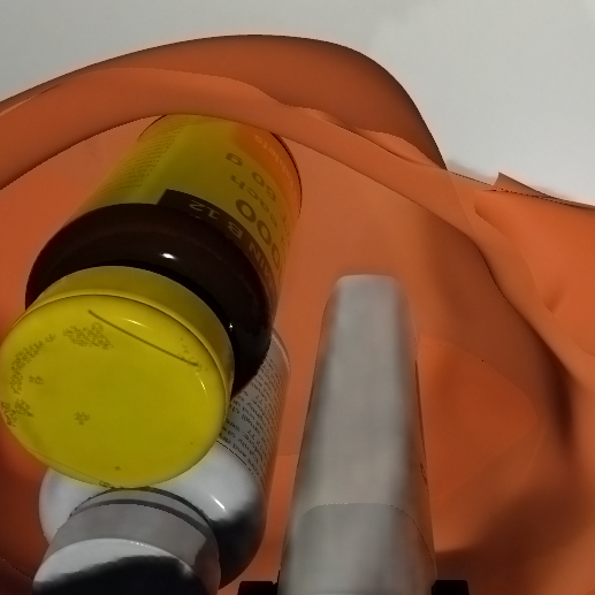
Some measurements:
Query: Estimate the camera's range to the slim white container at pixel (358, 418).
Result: 164 millimeters
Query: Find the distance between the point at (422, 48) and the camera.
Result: 213 millimeters
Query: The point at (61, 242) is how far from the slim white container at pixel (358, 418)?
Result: 68 millimeters
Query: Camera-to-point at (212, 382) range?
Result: 139 millimeters
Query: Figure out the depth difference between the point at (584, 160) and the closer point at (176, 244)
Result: 71 millimeters
